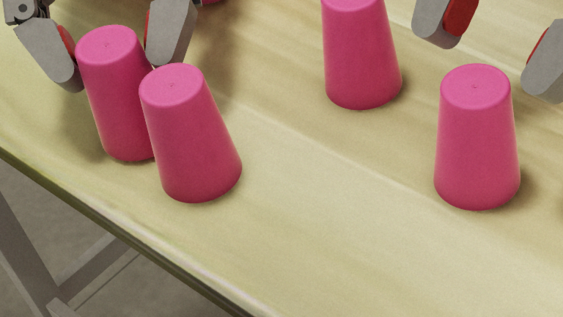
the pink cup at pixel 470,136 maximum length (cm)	9.8
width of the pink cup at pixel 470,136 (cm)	5.1
